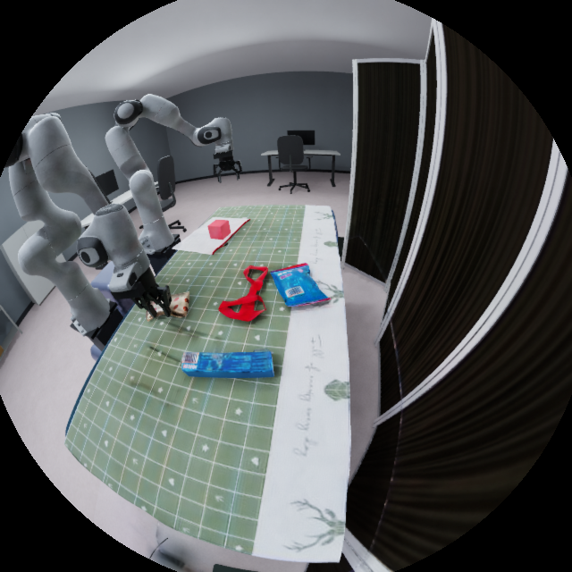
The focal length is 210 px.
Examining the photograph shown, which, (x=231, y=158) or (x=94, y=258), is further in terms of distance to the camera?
(x=231, y=158)

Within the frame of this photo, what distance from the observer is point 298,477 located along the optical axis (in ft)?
0.867

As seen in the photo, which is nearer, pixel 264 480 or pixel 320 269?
pixel 264 480

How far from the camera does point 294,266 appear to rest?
0.697 m

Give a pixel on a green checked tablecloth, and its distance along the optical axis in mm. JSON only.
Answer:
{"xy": [235, 432], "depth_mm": 335}

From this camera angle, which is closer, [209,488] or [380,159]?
[209,488]

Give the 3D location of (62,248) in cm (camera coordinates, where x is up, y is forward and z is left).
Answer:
(11.3, 36.2, 66.5)

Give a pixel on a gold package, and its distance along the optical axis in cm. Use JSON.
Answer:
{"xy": [180, 302], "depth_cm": 58.1}

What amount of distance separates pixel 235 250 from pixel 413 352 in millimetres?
818

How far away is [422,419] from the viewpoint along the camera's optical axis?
0.427 meters

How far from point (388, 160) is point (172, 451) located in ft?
5.417

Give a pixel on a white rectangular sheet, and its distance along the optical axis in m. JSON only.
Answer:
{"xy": [191, 242], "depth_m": 0.899}

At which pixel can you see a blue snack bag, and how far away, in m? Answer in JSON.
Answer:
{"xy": [307, 290], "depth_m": 0.587}

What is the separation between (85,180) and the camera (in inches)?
11.48

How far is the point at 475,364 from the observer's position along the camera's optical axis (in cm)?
29.8

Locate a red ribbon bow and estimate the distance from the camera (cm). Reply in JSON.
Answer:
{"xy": [248, 302], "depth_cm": 57.6}

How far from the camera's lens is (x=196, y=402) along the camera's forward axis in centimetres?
37.8

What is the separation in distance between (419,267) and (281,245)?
0.580 meters

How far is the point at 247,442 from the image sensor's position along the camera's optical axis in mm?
319

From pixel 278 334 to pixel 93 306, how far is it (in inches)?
24.89

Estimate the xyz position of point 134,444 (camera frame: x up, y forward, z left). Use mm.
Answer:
(-346, 280, 331)

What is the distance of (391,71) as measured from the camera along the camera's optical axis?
26.25 inches

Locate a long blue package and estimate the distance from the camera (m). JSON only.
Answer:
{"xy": [261, 362], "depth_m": 0.417}
